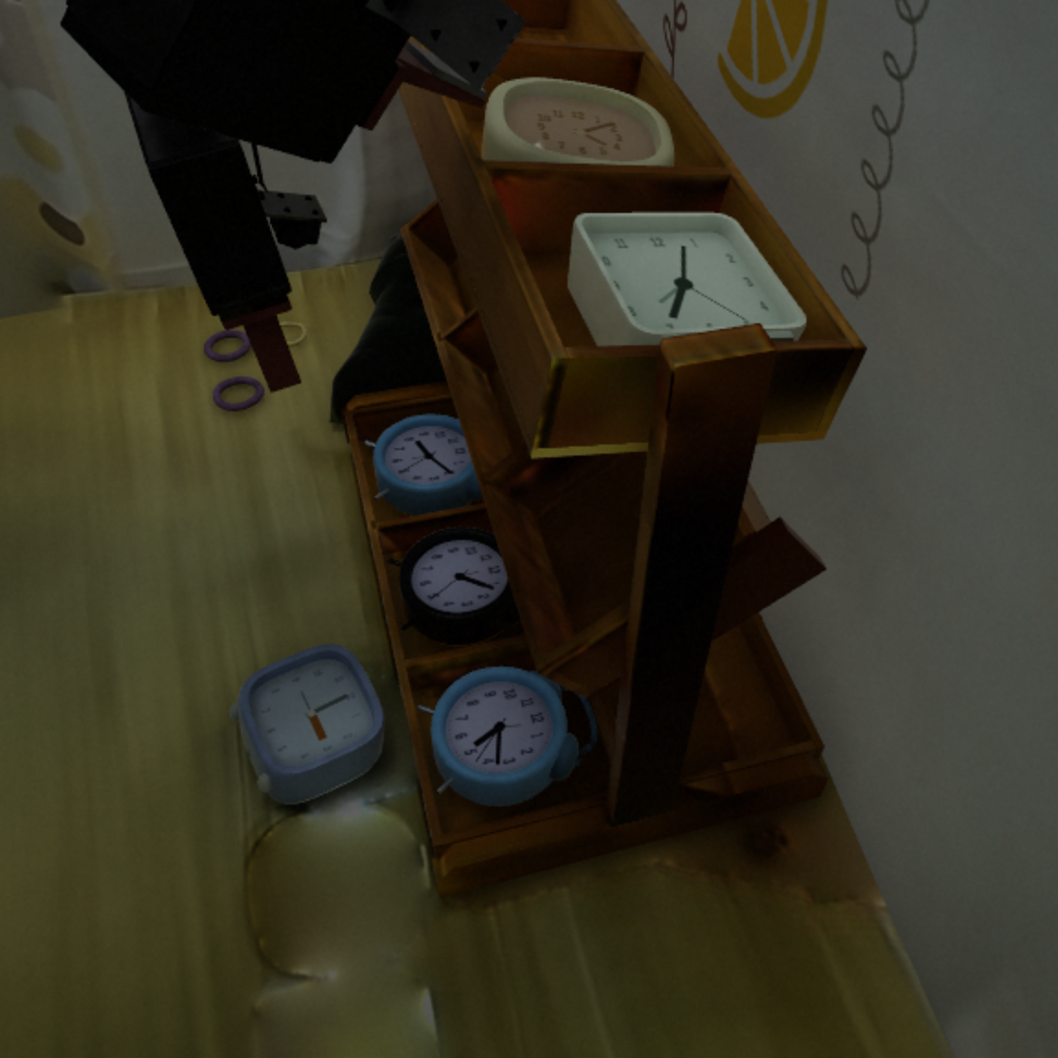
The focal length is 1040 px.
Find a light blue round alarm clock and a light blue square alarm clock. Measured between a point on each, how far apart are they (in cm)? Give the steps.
Light blue round alarm clock: pixel (509, 726), depth: about 67.4 cm
Light blue square alarm clock: pixel (287, 704), depth: about 68.8 cm
Difference across the image: about 14.9 cm
Depth difference = 68.8 - 67.4 = 1.4 cm
Total distance = sqrt(difference across the image^2 + depth difference^2) = sqrt(14.9^2 + 1.4^2) = 15.0 cm
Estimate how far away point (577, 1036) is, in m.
0.590
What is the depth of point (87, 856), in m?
0.647
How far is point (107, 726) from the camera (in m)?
0.707
